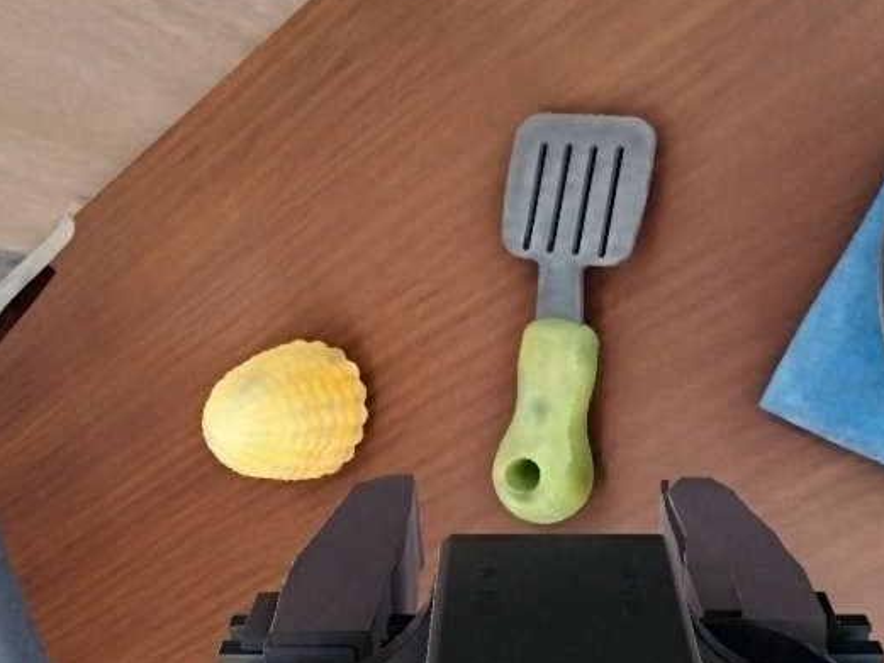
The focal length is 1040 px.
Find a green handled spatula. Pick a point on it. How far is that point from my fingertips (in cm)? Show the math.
Where the fingertips would meet: pixel (537, 518), depth ≈ 20.1 cm
Green handled spatula: pixel (555, 346), depth ≈ 23.1 cm
Ahead = object depth - fingertip depth = 23.1 - 20.1 = 3.0 cm
Right of the fingertips ≈ 0.5 cm
Down from the fingertips ≈ -3.4 cm
Straight-line distance = sqrt(ahead^2 + right^2 + down^2) = sqrt(3.0^2 + 0.5^2 + (-3.4)^2) = 4.6 cm
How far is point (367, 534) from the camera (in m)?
0.172
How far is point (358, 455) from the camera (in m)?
0.278
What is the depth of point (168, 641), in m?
0.319
